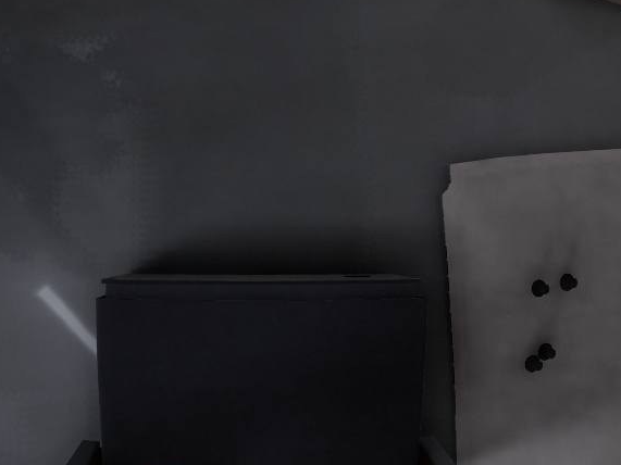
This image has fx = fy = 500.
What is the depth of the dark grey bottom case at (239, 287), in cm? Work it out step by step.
True size: about 6.6 cm
Opposite edges: (105, 287), (416, 287)
Apparent size = 416 - 105 = 311 px
Distance from the camera = focal length * true size / apparent size = 500 * 6.6 / 311 = 10.6 cm
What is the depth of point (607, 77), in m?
0.129
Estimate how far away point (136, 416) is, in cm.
10.0
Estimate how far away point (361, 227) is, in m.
0.128
